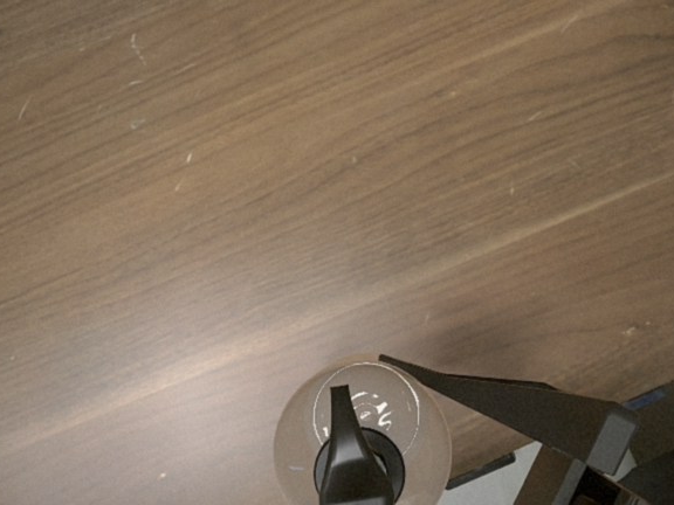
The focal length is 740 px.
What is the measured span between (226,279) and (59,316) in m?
0.095

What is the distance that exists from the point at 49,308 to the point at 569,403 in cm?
29.6

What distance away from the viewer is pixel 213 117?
16.82 inches

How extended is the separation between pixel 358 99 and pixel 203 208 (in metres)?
0.109

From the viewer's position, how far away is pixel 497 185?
0.426m

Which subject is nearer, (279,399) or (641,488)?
(279,399)

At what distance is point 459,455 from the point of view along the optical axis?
0.415 meters

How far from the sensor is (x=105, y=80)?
42.8 centimetres

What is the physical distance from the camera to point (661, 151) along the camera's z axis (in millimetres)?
429

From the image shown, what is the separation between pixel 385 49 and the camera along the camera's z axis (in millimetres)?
431

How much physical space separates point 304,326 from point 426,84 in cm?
15.7

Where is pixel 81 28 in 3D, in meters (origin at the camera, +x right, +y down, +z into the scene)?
(-0.147, -0.129, 0.430)

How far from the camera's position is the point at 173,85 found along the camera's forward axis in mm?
428

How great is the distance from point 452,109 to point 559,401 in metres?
0.227

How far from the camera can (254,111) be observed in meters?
0.428

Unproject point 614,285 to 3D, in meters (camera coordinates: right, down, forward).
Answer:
(0.161, 0.019, 0.423)

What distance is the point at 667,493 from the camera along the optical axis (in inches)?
32.24

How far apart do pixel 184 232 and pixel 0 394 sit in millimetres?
134

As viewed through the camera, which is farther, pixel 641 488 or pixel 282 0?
pixel 641 488

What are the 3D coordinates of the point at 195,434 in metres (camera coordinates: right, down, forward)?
(-0.078, 0.101, 0.415)

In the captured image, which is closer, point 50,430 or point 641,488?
point 50,430
